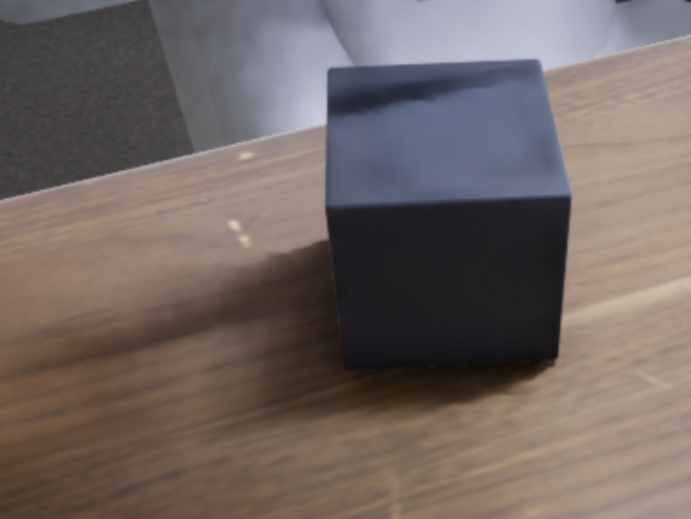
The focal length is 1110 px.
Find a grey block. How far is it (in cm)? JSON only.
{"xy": [441, 249], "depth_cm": 24.1}
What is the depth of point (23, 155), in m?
1.82
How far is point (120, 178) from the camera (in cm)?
32.2
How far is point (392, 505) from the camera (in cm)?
24.0
